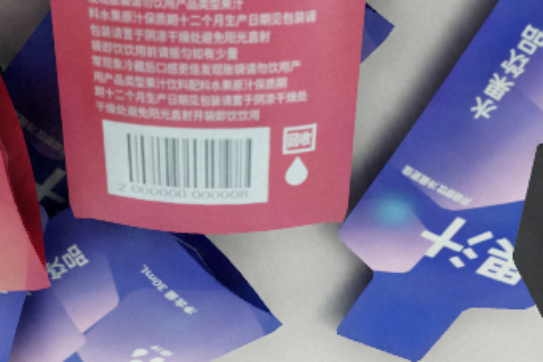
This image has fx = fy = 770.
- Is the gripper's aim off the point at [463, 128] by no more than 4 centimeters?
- no
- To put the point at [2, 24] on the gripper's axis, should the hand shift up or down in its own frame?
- down
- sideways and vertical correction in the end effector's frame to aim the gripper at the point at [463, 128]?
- right 6.6 centimeters and down 4.1 centimeters
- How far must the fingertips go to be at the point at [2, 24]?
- around 11.2 centimeters
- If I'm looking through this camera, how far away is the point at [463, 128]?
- around 19.6 centimeters
